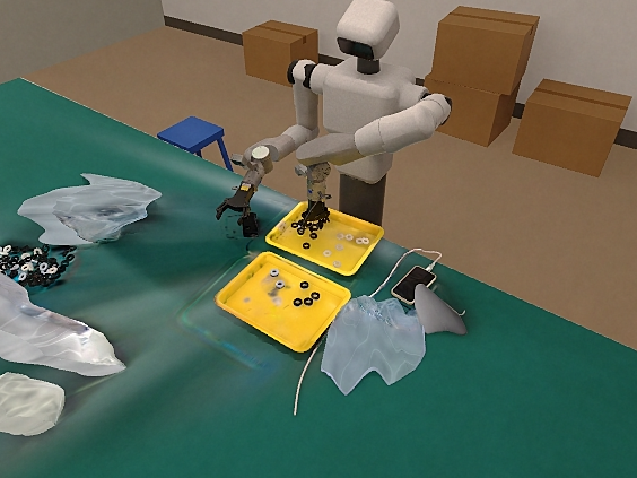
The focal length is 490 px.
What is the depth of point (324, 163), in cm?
136.4
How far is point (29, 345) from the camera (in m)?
1.17
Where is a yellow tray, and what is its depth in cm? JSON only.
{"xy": [294, 244], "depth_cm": 163.2}
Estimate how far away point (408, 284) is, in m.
1.47
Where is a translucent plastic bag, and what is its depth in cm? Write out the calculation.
Pixel: (384, 346)
Endpoints: (324, 352), (423, 328)
Size in pixels = √((423 - 324)² + (352 - 328)²) = 102 px
Real size ≈ 28.4 cm
Distance = focal length × real size / size in pixels = 490 × 28.4 / 102 = 136.4 cm
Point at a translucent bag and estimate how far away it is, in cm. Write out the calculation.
Pixel: (95, 210)
Endpoints: (18, 209), (145, 209)
Size in pixels = 145 - 18 = 127 px
Real size ≈ 41.6 cm
Distance = focal length × real size / size in pixels = 490 × 41.6 / 127 = 160.5 cm
